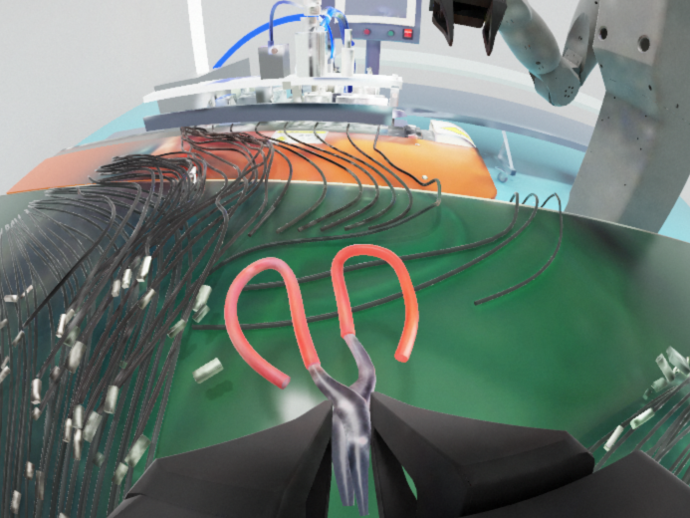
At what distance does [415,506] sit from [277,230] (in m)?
0.225

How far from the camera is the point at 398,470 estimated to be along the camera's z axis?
71 mm

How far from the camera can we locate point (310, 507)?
6.3cm

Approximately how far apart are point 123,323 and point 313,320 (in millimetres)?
128

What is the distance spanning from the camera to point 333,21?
600mm

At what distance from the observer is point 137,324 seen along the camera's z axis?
17.2 centimetres

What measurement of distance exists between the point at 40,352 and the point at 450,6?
0.533m

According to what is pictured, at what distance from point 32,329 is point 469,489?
0.309 m

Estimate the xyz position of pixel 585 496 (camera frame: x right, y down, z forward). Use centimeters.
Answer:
(2.8, 2.7, 1.9)

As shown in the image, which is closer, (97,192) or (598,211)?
(97,192)

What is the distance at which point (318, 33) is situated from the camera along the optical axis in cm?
33.6

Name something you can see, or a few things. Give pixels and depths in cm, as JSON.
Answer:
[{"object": "red handled scissors", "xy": [354, 435], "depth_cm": 8.8}, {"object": "black cable", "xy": [264, 246], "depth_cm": 23.8}]

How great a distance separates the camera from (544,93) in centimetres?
54.9

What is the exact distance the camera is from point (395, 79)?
375mm

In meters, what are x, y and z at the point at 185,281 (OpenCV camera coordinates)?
(-0.117, 0.017, 0.202)

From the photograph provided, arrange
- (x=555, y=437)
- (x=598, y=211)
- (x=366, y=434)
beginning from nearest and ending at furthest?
(x=555, y=437) < (x=366, y=434) < (x=598, y=211)

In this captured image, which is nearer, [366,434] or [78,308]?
[366,434]

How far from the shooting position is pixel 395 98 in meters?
0.384
